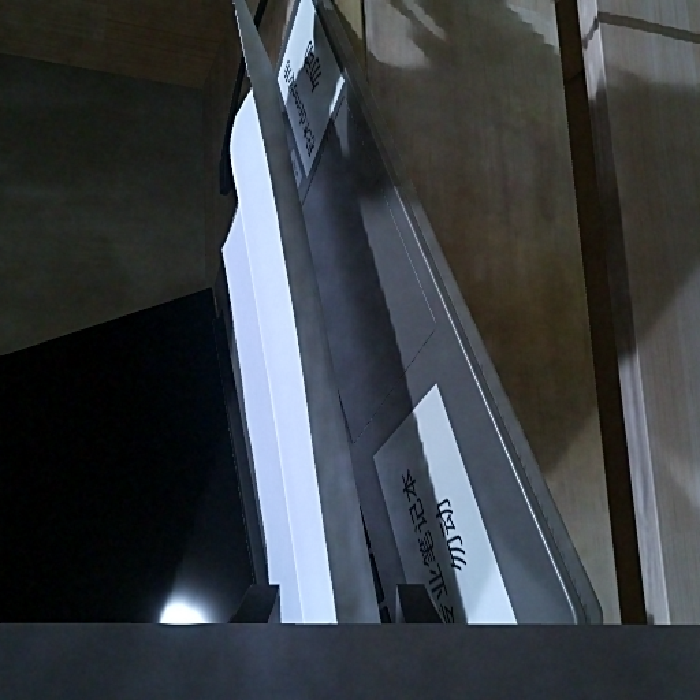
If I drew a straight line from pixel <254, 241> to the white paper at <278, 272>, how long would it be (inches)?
1.3 in
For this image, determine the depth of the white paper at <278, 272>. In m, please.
0.279 m
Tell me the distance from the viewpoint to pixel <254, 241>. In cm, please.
30.4 cm
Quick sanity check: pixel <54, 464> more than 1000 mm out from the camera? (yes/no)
no
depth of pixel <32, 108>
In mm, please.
668 mm
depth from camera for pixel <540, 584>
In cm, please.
15.6 cm
